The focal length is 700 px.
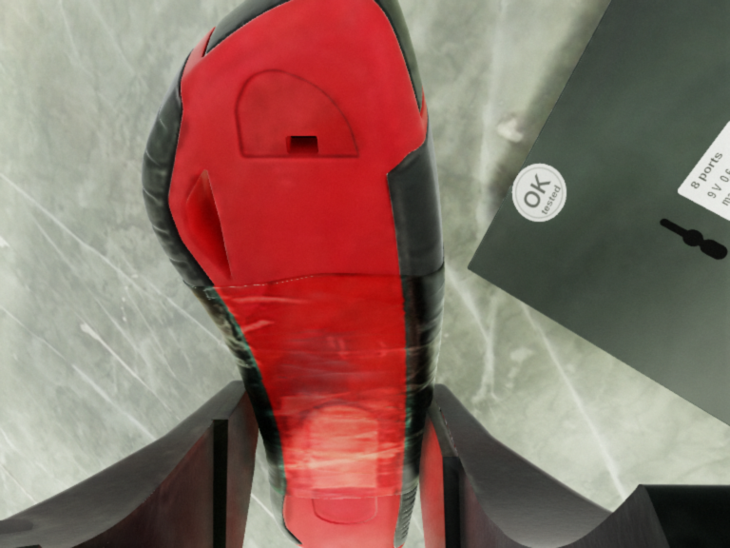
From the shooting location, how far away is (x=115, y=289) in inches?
14.46

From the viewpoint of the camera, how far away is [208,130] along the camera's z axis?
0.082 metres

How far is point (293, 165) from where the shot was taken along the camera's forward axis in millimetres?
85

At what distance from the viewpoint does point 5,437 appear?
1.679ft

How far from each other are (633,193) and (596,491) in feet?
0.457

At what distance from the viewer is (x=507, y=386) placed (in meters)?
0.275

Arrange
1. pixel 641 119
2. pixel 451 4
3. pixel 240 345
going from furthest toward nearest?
pixel 451 4 → pixel 641 119 → pixel 240 345

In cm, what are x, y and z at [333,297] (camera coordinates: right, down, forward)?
(-0.5, 0.3, 10.2)

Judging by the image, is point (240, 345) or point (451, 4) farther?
point (451, 4)

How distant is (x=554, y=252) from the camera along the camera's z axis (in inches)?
8.30

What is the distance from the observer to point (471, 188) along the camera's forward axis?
0.799 ft

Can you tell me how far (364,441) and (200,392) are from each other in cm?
26.0

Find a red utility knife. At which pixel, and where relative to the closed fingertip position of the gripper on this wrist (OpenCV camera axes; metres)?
(339, 359), offset (0.001, -0.007, -0.031)

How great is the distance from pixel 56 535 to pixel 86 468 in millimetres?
444

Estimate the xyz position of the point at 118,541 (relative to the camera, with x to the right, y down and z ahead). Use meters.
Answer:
(-0.027, 0.029, 0.076)

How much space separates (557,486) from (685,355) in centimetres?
13.6

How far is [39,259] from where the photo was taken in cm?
38.8

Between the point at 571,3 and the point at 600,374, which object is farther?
the point at 600,374
